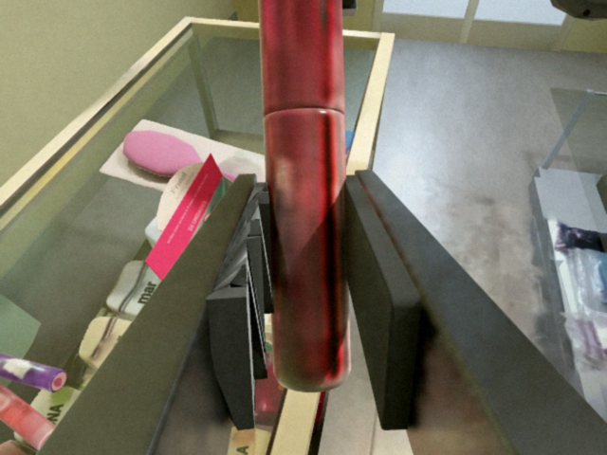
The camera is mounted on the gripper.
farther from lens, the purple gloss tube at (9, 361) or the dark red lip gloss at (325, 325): purple gloss tube
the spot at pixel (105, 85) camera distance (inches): 66.9
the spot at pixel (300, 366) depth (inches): 3.0
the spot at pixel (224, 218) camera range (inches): 2.3
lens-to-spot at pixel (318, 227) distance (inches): 2.9
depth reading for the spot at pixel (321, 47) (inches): 2.8
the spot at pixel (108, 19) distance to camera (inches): 65.0
